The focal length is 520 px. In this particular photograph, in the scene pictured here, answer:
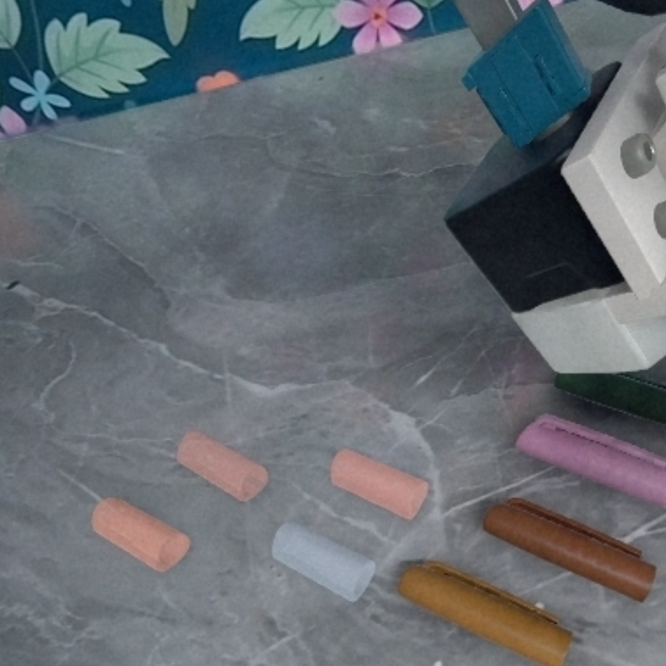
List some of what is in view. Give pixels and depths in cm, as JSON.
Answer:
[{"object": "green pen cap", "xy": [603, 388], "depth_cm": 18.7}, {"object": "ochre pen cap", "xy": [447, 586], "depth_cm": 15.4}, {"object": "brown pen cap", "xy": [530, 530], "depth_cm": 15.8}, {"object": "pink pen cap", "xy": [630, 468], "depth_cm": 16.1}]

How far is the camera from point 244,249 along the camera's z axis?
0.32m

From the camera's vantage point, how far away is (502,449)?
7.66 inches

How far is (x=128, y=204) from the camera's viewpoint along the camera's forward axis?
1.233 feet

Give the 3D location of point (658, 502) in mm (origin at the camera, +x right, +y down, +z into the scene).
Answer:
(114, 59, 156)

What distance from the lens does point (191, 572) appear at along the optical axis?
0.650 feet

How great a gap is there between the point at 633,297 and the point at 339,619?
0.478 ft

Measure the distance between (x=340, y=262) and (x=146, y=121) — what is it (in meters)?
0.22

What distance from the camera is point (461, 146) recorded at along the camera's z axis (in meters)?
0.33

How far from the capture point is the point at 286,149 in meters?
0.37

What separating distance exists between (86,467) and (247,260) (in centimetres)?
13.3

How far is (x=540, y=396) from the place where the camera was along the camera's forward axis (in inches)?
8.09

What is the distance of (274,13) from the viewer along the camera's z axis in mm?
450

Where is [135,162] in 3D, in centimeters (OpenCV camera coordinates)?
(-11.8, -9.9, 40.6)

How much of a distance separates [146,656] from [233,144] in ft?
1.02
